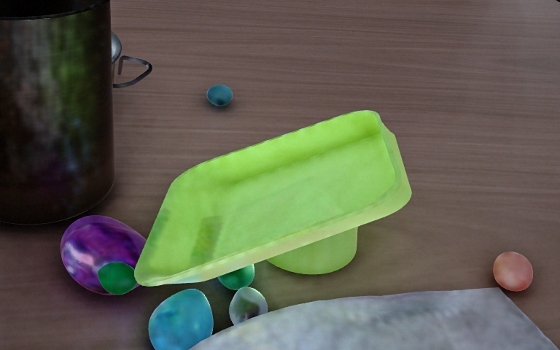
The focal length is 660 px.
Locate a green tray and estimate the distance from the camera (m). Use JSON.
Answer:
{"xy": [297, 204], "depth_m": 0.264}

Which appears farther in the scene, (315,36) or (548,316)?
(315,36)

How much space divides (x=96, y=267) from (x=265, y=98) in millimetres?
194

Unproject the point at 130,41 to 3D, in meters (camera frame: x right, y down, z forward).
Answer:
(-0.104, -0.093, 0.454)

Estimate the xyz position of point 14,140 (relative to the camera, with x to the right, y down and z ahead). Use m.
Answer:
(-0.101, -0.013, 0.248)

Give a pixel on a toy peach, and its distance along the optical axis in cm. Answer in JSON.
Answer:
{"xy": [508, 271], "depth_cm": 26.7}

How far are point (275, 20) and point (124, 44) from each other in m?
0.130

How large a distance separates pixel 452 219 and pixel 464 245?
20 mm

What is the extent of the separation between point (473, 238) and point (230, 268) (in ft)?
0.431

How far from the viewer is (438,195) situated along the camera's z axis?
328 mm

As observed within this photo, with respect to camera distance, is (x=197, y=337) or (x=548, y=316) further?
(x=548, y=316)

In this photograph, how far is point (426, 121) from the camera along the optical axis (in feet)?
1.299

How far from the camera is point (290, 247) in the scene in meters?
0.223

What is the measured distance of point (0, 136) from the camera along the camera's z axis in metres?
0.247

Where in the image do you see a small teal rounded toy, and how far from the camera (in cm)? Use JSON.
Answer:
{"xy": [219, 95], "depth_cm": 37.9}

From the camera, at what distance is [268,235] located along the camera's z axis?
247mm

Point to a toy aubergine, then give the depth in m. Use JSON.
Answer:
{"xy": [98, 240], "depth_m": 0.237}

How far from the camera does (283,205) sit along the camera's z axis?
26.7 cm

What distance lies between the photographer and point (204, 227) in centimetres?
26.3

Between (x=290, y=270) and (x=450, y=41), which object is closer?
(x=290, y=270)

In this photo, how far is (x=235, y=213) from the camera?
0.273 metres
